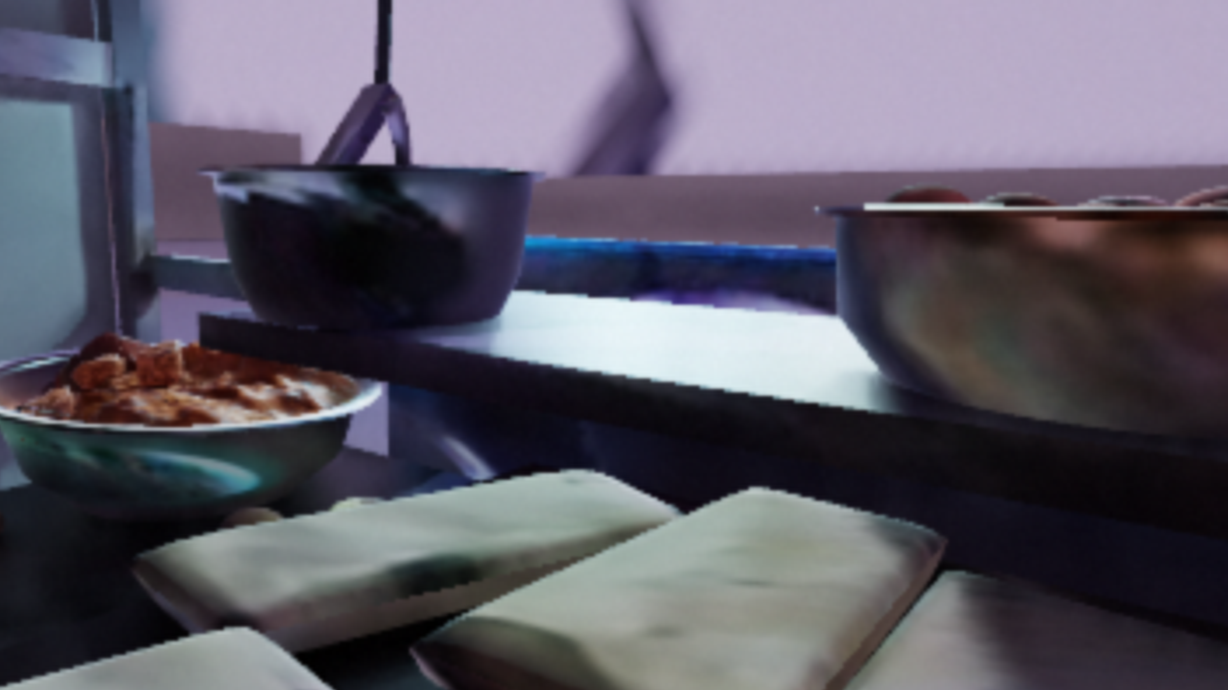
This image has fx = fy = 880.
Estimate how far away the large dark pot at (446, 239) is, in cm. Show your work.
Actual size ≈ 19.1 cm
Edges: (228, 246), (523, 246)
Size in pixels = 523 - 228 = 295 px
Distance = focal length · actual size / size in pixels = 880 · 19.1 / 295 = 57.0 cm
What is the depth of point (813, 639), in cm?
21.2
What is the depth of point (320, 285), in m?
0.53
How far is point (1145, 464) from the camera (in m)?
0.29
